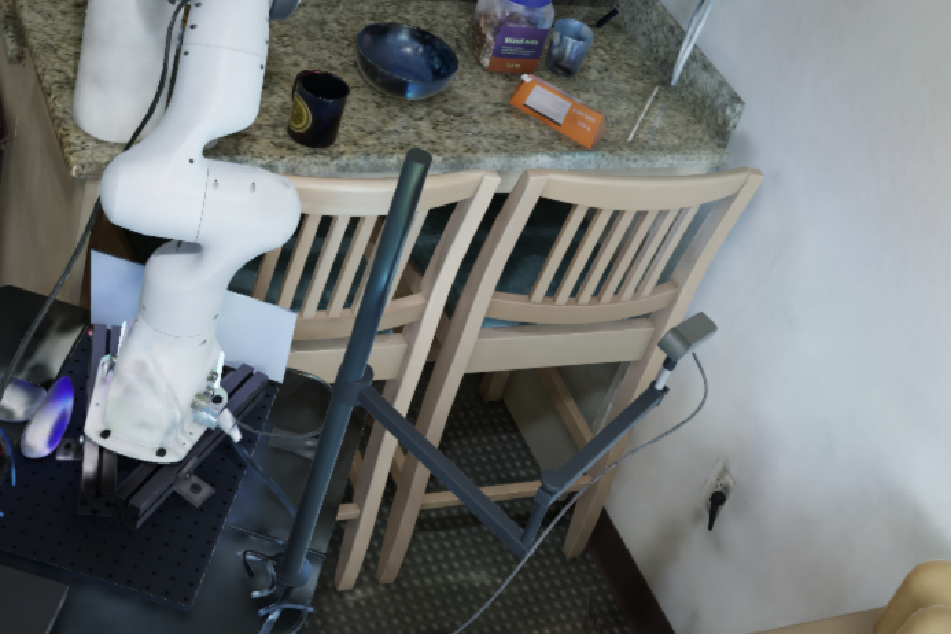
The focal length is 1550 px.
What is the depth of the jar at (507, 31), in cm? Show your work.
Actual size ≈ 14.9 cm
Edge pixels: (470, 18), (544, 44)
Size in pixels = √((544 − 470)² + (44 − 18)²) = 78 px
Distance from the camera = focal length × actual size / size in pixels = 1550 × 14.9 / 78 = 296.1 cm
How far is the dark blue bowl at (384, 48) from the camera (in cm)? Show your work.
Actual size ≈ 18.5 cm
Edge pixels: (355, 45), (452, 77)
Size in pixels = √((452 − 355)² + (77 − 45)²) = 102 px
Distance from the camera = focal length × actual size / size in pixels = 1550 × 18.5 / 102 = 281.1 cm
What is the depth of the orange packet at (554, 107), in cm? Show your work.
Actual size ≈ 17.9 cm
Edge pixels: (517, 85), (603, 135)
Size in pixels = √((603 − 517)² + (135 − 85)²) = 99 px
Distance from the camera = focal length × actual size / size in pixels = 1550 × 17.9 / 99 = 280.3 cm
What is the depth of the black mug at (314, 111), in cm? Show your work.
Actual size ≈ 12.6 cm
Edge pixels: (306, 146), (325, 71)
Size in pixels = √((325 − 306)² + (146 − 71)²) = 77 px
Distance from the camera = focal length × actual size / size in pixels = 1550 × 12.6 / 77 = 253.6 cm
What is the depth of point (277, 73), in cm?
264.9
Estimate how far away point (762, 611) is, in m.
2.85
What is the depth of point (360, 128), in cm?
259.1
